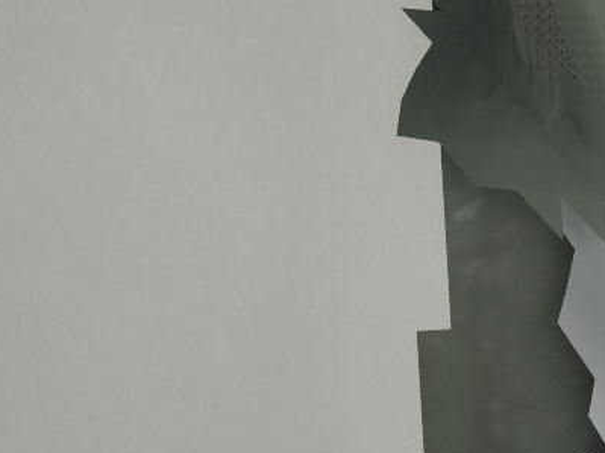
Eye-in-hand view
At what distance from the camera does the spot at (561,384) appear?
187 mm.
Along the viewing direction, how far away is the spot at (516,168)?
159 mm.
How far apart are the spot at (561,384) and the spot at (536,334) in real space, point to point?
17 mm.
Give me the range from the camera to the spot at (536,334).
189 mm.
